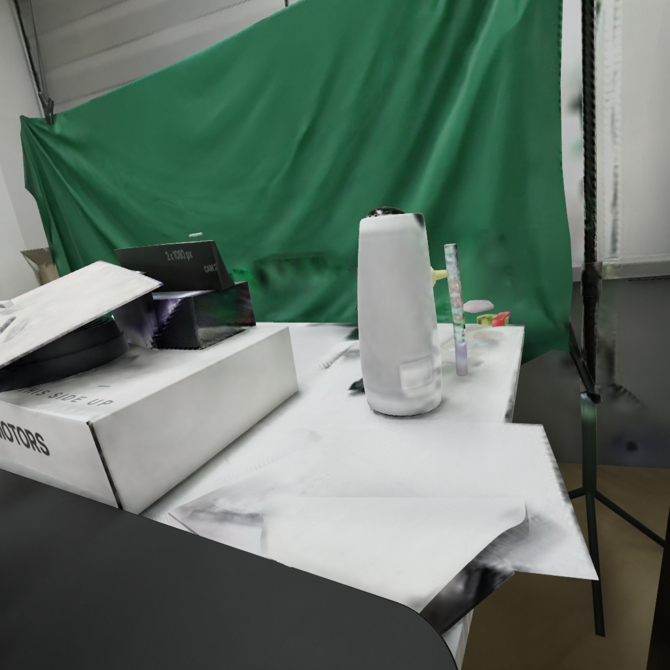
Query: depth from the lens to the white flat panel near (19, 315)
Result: Around 50.1 centimeters
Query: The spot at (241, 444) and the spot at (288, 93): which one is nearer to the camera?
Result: The spot at (241, 444)
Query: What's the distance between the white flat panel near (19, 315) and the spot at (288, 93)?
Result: Around 88.1 centimeters
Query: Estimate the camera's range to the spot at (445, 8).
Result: Around 81.0 centimeters
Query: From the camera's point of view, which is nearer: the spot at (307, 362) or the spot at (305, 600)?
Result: The spot at (305, 600)
